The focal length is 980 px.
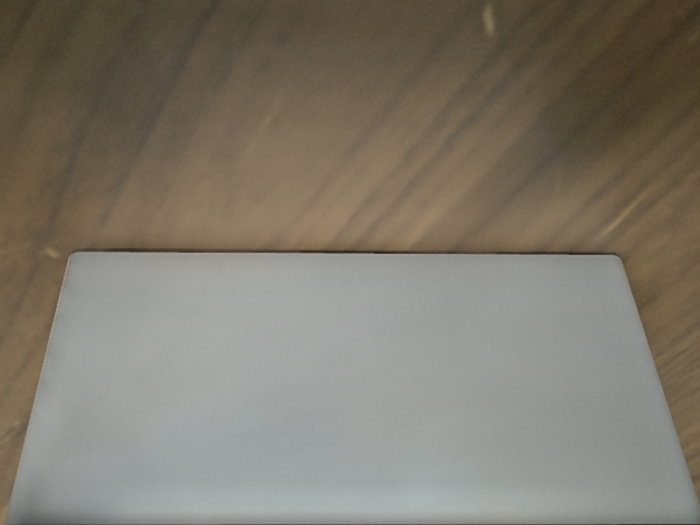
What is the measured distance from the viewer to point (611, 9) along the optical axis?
156mm

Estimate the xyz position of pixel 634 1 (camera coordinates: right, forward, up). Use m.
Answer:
(0.045, 0.155, 0.041)

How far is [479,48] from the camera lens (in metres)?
0.160

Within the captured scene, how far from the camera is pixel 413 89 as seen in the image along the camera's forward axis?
0.165 m

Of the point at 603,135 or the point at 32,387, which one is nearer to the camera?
the point at 603,135

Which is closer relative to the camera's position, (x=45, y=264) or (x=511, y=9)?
(x=511, y=9)

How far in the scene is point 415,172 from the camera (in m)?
0.178

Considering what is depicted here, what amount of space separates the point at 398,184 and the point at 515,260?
2.9 cm

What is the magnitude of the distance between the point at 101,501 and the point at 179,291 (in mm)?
45

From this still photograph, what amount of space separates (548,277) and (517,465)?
0.143ft

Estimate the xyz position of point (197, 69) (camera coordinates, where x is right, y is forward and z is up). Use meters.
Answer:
(-0.025, 0.161, 0.032)

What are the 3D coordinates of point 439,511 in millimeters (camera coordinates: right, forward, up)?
(14, 152, -38)

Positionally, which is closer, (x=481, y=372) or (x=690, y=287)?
(x=481, y=372)

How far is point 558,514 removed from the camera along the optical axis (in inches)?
5.99

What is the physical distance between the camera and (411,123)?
170 mm

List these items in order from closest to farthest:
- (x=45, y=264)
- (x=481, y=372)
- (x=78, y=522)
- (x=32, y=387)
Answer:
1. (x=78, y=522)
2. (x=481, y=372)
3. (x=45, y=264)
4. (x=32, y=387)

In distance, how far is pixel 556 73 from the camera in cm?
16.4

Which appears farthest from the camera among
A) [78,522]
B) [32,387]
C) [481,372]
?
[32,387]

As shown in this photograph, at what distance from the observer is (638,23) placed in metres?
0.158

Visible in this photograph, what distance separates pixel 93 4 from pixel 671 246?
0.117 m

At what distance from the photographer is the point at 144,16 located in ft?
0.505

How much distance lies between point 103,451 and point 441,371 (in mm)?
58
